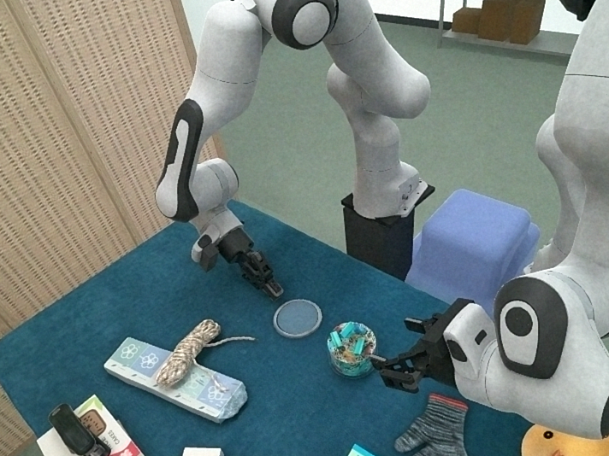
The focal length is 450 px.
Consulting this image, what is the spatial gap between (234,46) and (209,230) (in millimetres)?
399

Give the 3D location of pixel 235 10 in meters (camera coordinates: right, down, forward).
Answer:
(-0.110, -0.349, 0.724)

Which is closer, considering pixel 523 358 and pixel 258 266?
pixel 523 358

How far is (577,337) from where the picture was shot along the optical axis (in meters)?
0.467

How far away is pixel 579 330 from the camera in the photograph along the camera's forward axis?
468 millimetres

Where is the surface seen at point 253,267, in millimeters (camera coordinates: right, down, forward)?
(-111, 86, 983)

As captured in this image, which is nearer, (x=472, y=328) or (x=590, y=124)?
(x=590, y=124)

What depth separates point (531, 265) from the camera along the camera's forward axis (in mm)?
988

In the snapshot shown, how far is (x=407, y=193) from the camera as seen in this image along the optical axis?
3.943 feet

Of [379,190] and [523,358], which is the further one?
[379,190]

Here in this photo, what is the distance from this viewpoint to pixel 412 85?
921 mm

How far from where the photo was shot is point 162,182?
2.888ft

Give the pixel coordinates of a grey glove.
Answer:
(431,431)

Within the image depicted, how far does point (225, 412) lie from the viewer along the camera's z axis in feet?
2.663

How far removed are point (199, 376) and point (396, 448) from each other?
0.383 metres

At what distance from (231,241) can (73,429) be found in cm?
44.2

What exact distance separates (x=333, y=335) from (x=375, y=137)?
474 millimetres

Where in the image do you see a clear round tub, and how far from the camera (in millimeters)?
[343,339], 856 millimeters

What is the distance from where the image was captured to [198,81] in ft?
2.588

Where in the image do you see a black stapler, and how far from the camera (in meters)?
(65, 421), 0.749 meters
